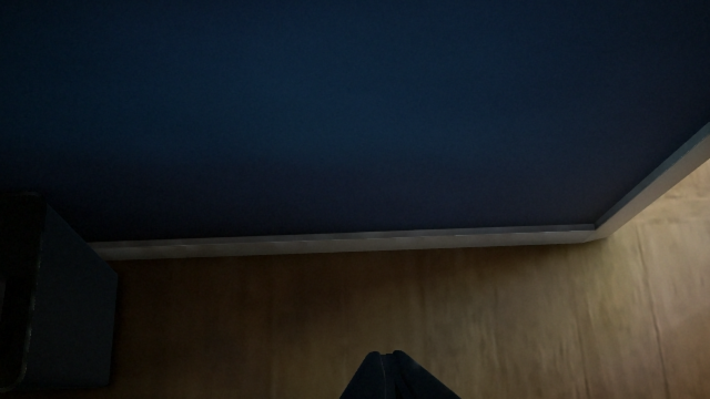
farther from viewpoint the spot at (34, 289) vs the spot at (8, 306)	the spot at (8, 306)
estimated depth of the spot at (398, 370)	8 centimeters
sensor-to-spot at (18, 347) distance	110 centimeters
the spot at (375, 377) distance from lens	7 centimeters
the spot at (391, 395) camera range	7 centimeters
the spot at (113, 347) distance from viewpoint	109 centimeters
